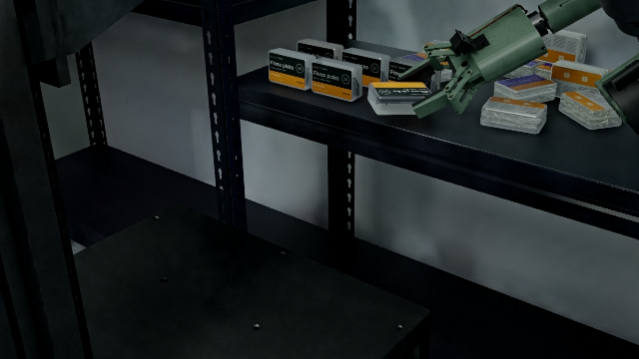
Q: I'm wondering how far pixel (339, 276) is from the clear floss pick box near (510, 112).
A: 350 mm
Q: I'm wondering how far pixel (0, 54) is from pixel (174, 322).
A: 493 mm
Q: I'm wondering how far pixel (119, 265) is from pixel (90, 256).
A: 59 mm
Q: I'm wondering how far pixel (163, 239) is from pixel (204, 276).
A: 136 mm
Q: Estimate the distance between the camera and pixel (119, 265).
A: 1130 mm
